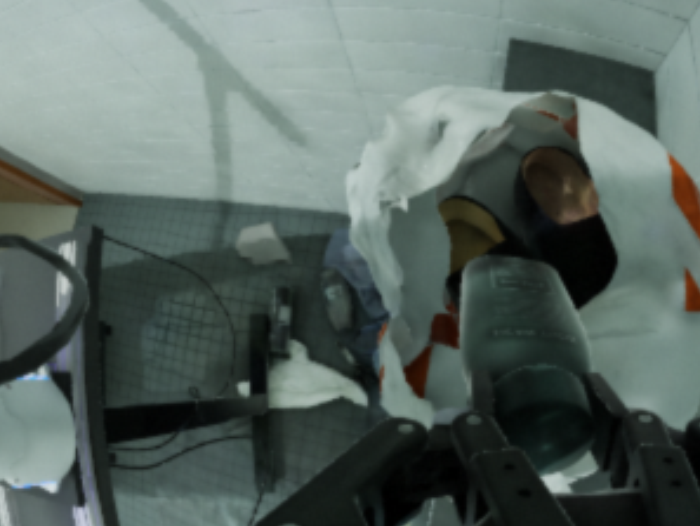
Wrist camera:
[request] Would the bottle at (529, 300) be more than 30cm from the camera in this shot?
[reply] Nope.
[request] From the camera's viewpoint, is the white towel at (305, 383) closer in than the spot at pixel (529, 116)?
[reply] Nope.
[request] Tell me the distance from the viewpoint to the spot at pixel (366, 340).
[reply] Measured from the camera, the spot at pixel (366, 340) is 138.1cm away.
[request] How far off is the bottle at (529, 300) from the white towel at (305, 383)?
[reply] In the real scene, the white towel at (305, 383) and the bottle at (529, 300) are separated by 128.7cm, point to point.
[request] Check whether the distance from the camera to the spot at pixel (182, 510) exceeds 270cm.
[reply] Nope.
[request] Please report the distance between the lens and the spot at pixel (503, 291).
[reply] The spot at pixel (503, 291) appears at a camera distance of 19.6cm.
